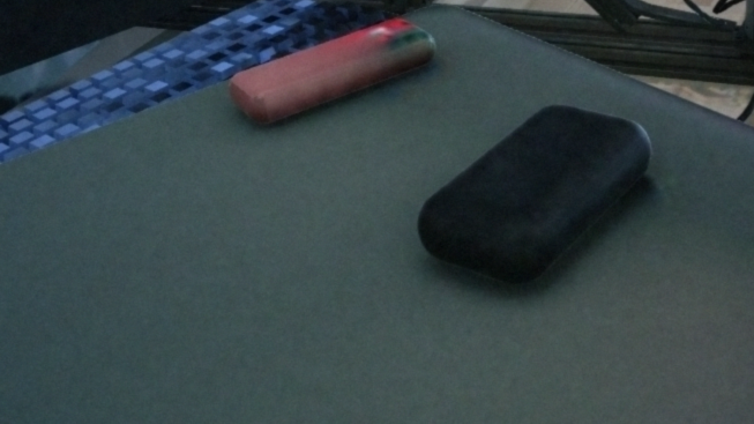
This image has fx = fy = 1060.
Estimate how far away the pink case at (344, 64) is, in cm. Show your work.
True size ≈ 11.9 cm
Edge pixels: (235, 104), (429, 34)
Apparent size = √((429 − 235)² + (104 − 34)²) = 206 px
Depth = focal length × true size ÷ apparent size = 1060 × 11.9 ÷ 206 = 61.2 cm
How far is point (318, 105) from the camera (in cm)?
59.6
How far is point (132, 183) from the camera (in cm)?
54.2
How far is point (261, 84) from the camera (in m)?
0.57
